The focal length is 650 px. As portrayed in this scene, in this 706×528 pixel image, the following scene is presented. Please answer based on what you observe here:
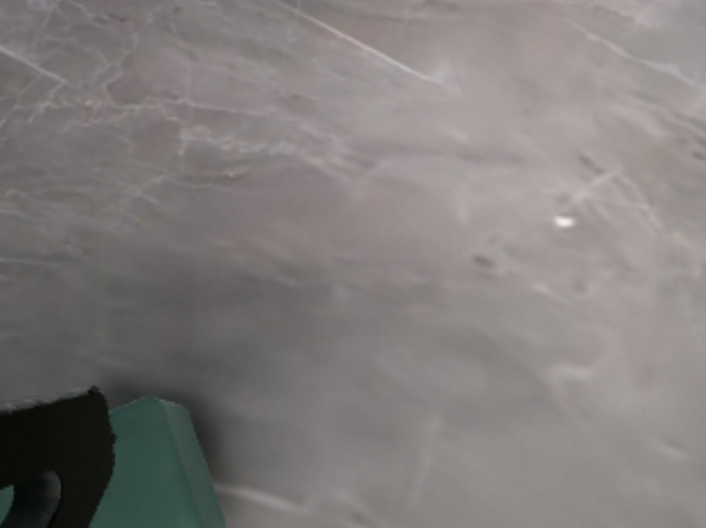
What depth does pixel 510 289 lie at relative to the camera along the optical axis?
0.20m

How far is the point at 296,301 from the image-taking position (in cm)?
20.6

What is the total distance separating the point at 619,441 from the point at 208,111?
16.9cm

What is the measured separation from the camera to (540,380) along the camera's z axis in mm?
192

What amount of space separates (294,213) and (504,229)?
0.07 m

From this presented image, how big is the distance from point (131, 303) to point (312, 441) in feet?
0.23

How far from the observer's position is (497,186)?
0.21m

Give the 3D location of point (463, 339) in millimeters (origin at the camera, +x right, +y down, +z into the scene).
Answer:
(34, 23, 198)

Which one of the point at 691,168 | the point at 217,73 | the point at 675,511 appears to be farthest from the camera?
the point at 217,73

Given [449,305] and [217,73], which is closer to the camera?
[449,305]

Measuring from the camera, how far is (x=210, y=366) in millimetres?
202

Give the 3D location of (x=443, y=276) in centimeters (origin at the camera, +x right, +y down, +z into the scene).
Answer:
(2.9, 0.4, 20.5)

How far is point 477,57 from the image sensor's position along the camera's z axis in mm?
228

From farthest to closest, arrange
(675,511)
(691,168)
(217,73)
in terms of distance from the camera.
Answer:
1. (217,73)
2. (691,168)
3. (675,511)

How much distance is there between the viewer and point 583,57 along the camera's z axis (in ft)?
0.74

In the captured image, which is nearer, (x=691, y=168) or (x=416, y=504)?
(x=416, y=504)

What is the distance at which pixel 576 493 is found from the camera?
0.595 feet

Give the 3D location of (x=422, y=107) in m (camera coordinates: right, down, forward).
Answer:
(0.024, -0.054, 0.224)

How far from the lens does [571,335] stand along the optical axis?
0.20 m

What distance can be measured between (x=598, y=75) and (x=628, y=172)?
1.49 inches

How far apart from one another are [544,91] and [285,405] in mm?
136

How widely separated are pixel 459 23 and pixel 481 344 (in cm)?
11.6
